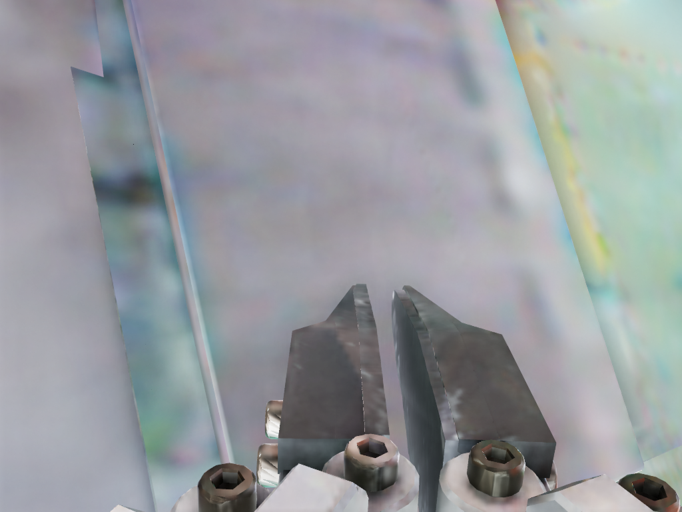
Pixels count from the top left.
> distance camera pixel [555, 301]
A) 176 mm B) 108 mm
A
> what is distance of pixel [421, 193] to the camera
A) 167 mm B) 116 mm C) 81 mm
A
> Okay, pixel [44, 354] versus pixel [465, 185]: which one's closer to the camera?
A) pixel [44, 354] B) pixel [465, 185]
A
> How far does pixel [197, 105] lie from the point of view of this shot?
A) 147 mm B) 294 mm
A
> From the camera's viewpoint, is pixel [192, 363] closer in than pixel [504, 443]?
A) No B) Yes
A
